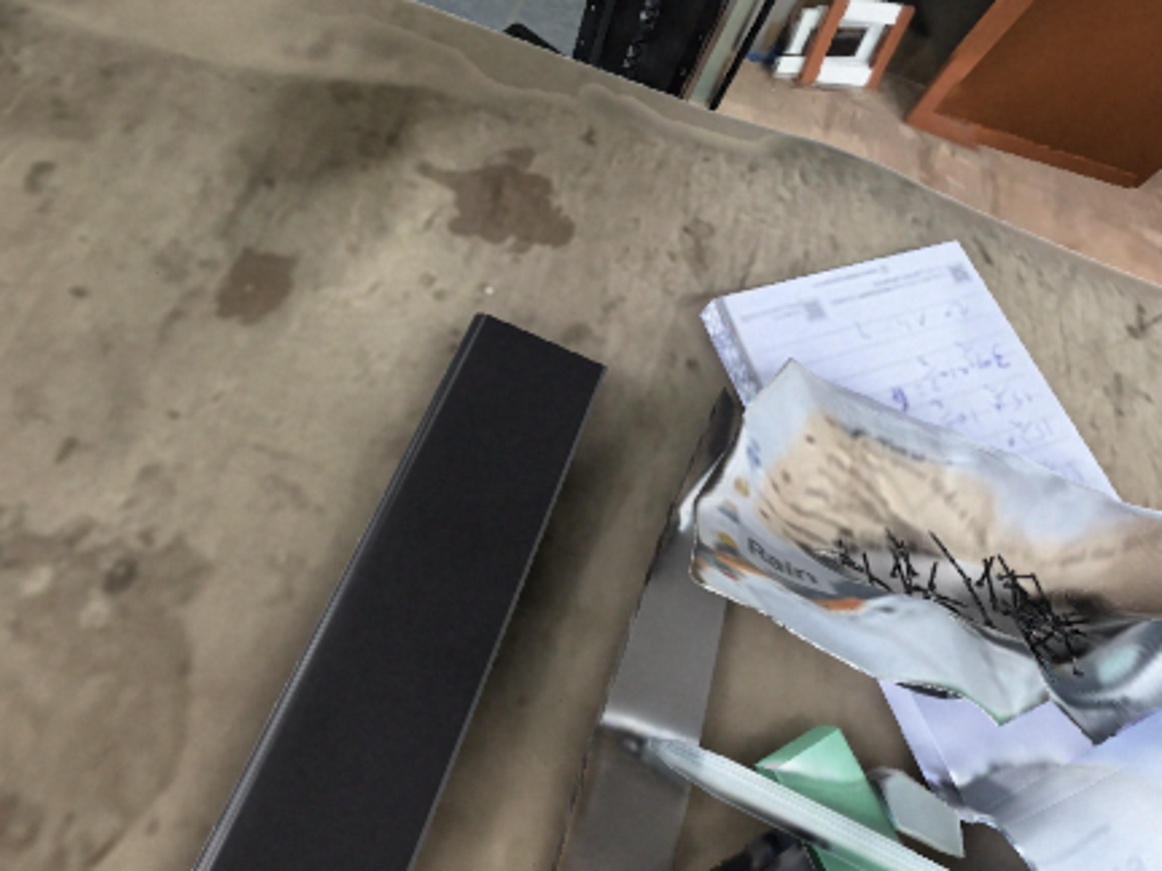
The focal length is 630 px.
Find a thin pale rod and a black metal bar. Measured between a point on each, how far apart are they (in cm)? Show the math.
Thin pale rod: pixel (867, 845), depth ≈ 14.7 cm
Black metal bar: pixel (340, 826), depth ≈ 13.2 cm
Difference across the image ≈ 12.0 cm
Depth difference = 14.7 − 13.2 = 1.5 cm
Distance = √(difference across the image² + depth difference²) = √(12.0² + 1.5²) = 12.1 cm
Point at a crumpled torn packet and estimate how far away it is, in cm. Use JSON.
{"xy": [800, 487], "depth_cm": 17.0}
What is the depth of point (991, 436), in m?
0.204
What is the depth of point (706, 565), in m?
0.118
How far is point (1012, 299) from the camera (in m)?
0.243
